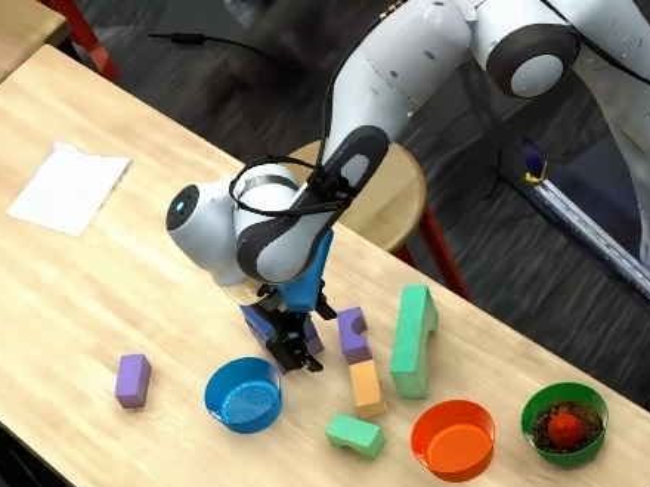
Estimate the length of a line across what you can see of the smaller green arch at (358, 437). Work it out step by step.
Real size ≈ 8.5 cm
Edges: (327, 426), (383, 446)
Size in pixels = √((383 − 327)² + (446 − 426)²) = 59 px
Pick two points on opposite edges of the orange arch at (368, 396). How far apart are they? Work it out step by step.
Real size ≈ 8.4 cm
Edges: (362, 361), (373, 417)
Size in pixels = √((373 − 362)² + (417 − 361)²) = 57 px
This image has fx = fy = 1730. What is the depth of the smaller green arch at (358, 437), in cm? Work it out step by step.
Distance from the camera = focal length × real size / size in pixels = 1730 × 8.5 / 59 = 249.2 cm
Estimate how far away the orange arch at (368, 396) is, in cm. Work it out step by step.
Distance from the camera = focal length × real size / size in pixels = 1730 × 8.4 / 57 = 254.9 cm
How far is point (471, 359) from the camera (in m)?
2.524
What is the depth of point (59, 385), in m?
2.746
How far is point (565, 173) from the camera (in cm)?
280.2
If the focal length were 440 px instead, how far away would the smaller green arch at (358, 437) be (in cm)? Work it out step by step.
Distance from the camera = focal length × real size / size in pixels = 440 × 8.5 / 59 = 63.4 cm
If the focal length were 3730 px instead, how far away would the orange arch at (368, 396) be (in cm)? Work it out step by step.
Distance from the camera = focal length × real size / size in pixels = 3730 × 8.4 / 57 = 549.7 cm
